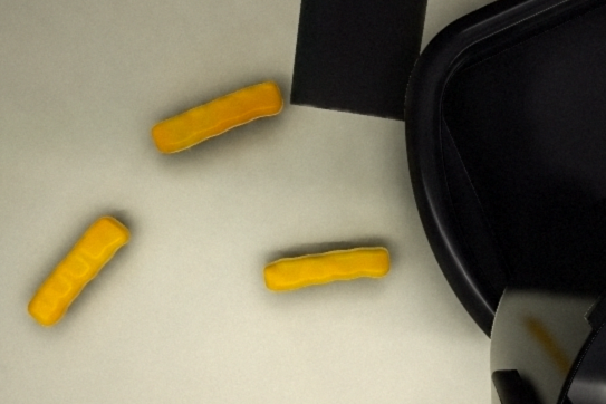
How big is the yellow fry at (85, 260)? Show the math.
Actual span ≈ 5.3 cm
Edge pixels: (35, 319), (119, 222)
Span in the image = √((119 − 35)² + (319 − 222)²) = 128 px
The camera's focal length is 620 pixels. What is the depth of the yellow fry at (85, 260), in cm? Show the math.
Distance from the camera = focal length × actual span ÷ span in the image = 620 × 5.3 ÷ 128 = 25.7 cm
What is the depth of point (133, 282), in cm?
26.6
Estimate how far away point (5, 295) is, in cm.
26.4
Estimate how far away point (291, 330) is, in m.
0.275
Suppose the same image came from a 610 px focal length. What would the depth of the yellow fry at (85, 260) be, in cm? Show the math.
Distance from the camera = focal length × actual span ÷ span in the image = 610 × 5.3 ÷ 128 = 25.3 cm
